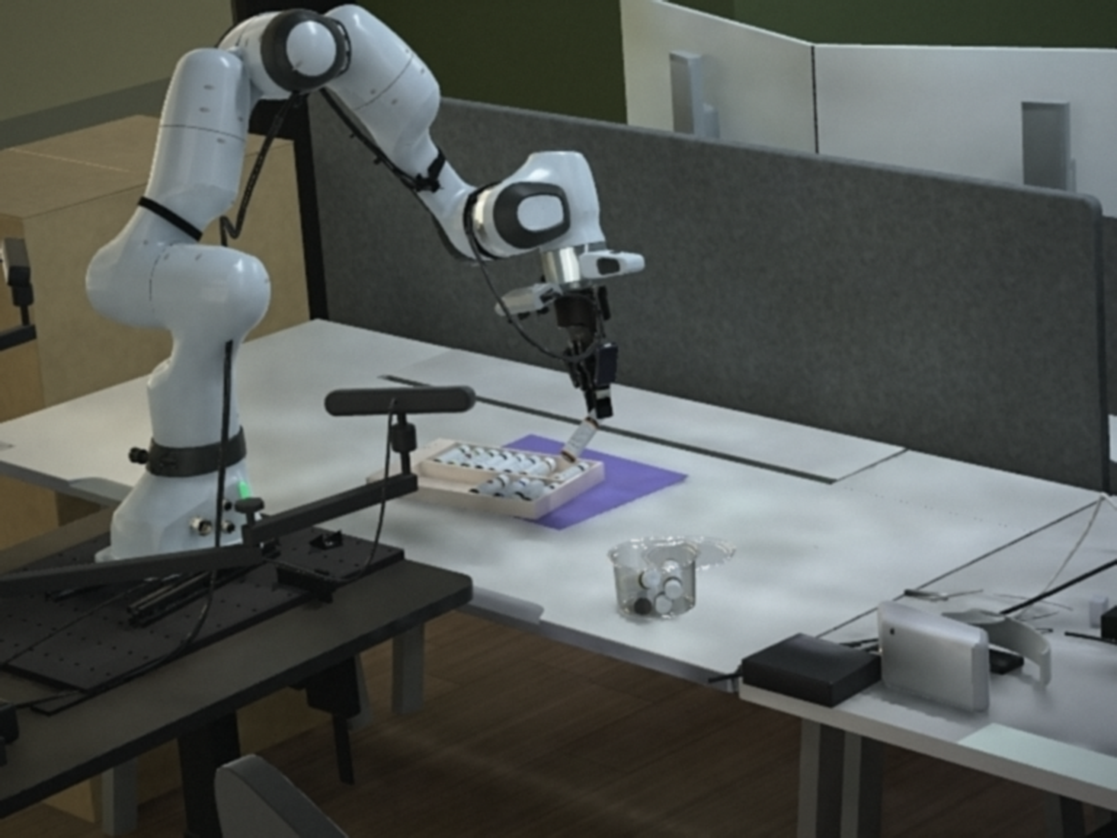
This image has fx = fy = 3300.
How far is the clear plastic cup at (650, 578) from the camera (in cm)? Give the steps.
Actual size ≈ 9.9 cm
Edges: (615, 578), (694, 578)
Apparent size = 694 - 615 = 79 px
Depth = focal length · actual size / apparent size = 3300 · 9.9 / 79 = 413.5 cm
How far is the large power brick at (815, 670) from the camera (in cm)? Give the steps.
Actual size ≈ 14.6 cm
Edges: (753, 653), (871, 686)
Apparent size = √((871 - 753)² + (686 - 653)²) = 123 px
Depth = focal length · actual size / apparent size = 3300 · 14.6 / 123 = 391.7 cm
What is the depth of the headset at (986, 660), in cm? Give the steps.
Actual size ≈ 20.4 cm
Edges: (878, 650), (1051, 667)
Apparent size = √((1051 - 878)² + (667 - 650)²) = 174 px
Depth = focal length · actual size / apparent size = 3300 · 20.4 / 174 = 386.9 cm
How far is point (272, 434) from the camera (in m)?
4.952
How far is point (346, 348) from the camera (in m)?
5.357
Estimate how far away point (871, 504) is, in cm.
448.0
